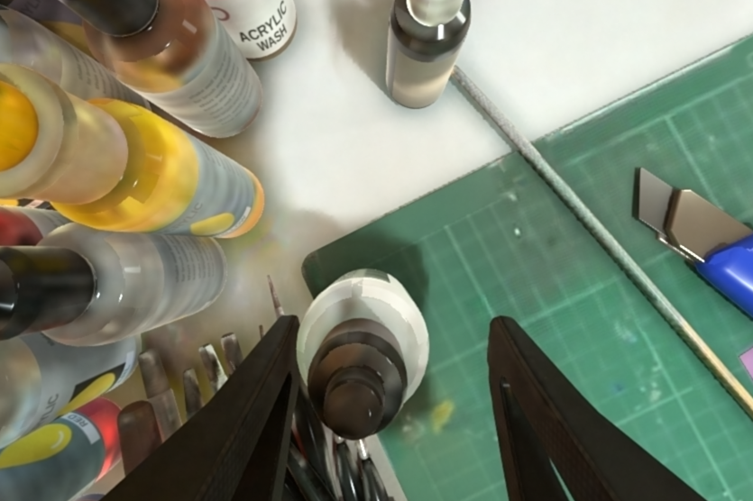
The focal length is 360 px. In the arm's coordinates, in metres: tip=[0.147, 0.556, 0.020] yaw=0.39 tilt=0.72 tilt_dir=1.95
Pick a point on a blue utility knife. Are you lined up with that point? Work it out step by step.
Blue utility knife: at (721, 252)
Going straight down, the gripper lands at: (389, 305)
Gap right in the image: about 0.123 m
Gap up in the image: about 0.023 m
Image right, in the arm's axes = (cos(yaw), sin(yaw)) = (cos(0.39), sin(0.39)) = (0.925, 0.380)
Image up, in the arm's axes = (-sin(yaw), cos(yaw)) = (-0.380, 0.925)
Move = gap right * image right + gap up * image up = 0.123 * (0.925, 0.380) + 0.023 * (-0.380, 0.925) = (0.105, 0.068) m
New position = tip + move = (0.147, 0.556) + (0.105, 0.068) = (0.252, 0.624) m
Distance to move = sqrt(0.105^2 + 0.068^2) = 0.125 m
Lined up (within 0.02 m)? 0.125 >= 0.02, so no
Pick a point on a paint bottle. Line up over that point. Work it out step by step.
Paint bottle: at (163, 22)
Going straight down, the gripper lands at: (389, 305)
Gap right in the image: about -0.062 m
Gap up in the image: about 0.082 m
Image right, in the arm's axes = (cos(yaw), sin(yaw)) = (cos(0.39), sin(0.39)) = (0.925, 0.380)
Image up, in the arm's axes = (-sin(yaw), cos(yaw)) = (-0.380, 0.925)
Move = gap right * image right + gap up * image up = -0.062 * (0.925, 0.380) + 0.082 * (-0.380, 0.925) = (-0.089, 0.052) m
New position = tip + move = (0.147, 0.556) + (-0.089, 0.052) = (0.058, 0.608) m
Distance to move = sqrt((-0.089)^2 + 0.052^2) = 0.103 m
Lined up before moving (within 0.02 m)? 0.103 >= 0.02, so no
